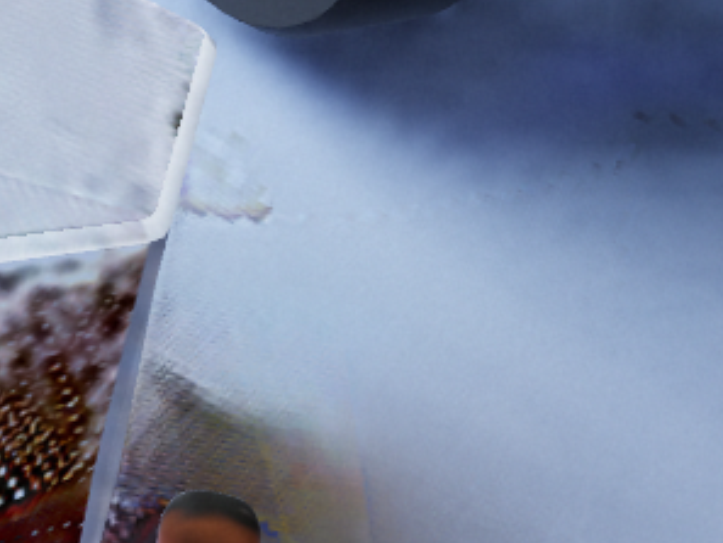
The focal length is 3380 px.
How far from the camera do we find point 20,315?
62.9 centimetres

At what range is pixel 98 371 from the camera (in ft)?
2.11

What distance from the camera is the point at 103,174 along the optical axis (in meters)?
0.64

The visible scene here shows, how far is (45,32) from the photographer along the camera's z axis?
0.67 m

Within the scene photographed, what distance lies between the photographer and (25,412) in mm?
642

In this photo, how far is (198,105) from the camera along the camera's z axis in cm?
66.6

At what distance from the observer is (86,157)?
25.37 inches
